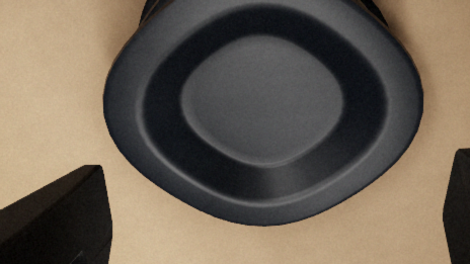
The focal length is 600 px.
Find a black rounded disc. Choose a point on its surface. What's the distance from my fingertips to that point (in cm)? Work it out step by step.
Where the fingertips would meet: at (277, 188), depth ≈ 9.8 cm
Black rounded disc: at (269, 96), depth ≈ 13.4 cm
Forward = object depth - fingertip depth = 13.4 - 9.8 = 3.6 cm
Right of the fingertips ≈ -0.1 cm
Down from the fingertips ≈ -1.8 cm
Straight-line distance = sqrt(forward^2 + right^2 + down^2) = sqrt(3.6^2 + (-0.1)^2 + (-1.8)^2) = 4.0 cm
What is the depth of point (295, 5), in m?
0.117
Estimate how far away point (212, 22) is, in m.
0.119
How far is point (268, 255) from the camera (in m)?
0.181
